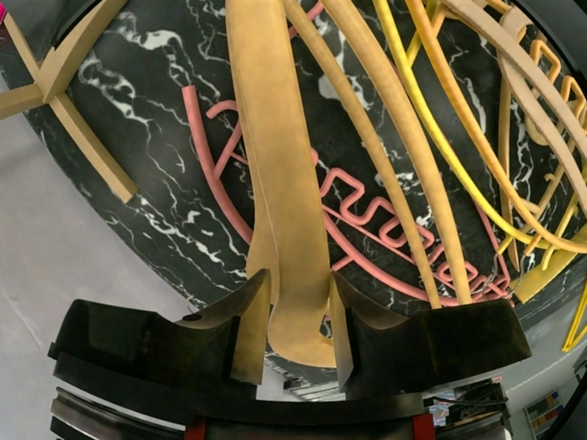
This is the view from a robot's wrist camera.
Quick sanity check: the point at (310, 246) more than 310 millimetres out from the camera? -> no
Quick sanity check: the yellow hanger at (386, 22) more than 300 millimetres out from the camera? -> no
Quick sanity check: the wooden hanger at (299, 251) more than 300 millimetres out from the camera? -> no
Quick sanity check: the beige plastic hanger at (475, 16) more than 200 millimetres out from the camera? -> no
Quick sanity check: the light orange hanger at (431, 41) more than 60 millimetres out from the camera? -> yes
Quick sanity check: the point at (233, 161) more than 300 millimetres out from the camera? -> no
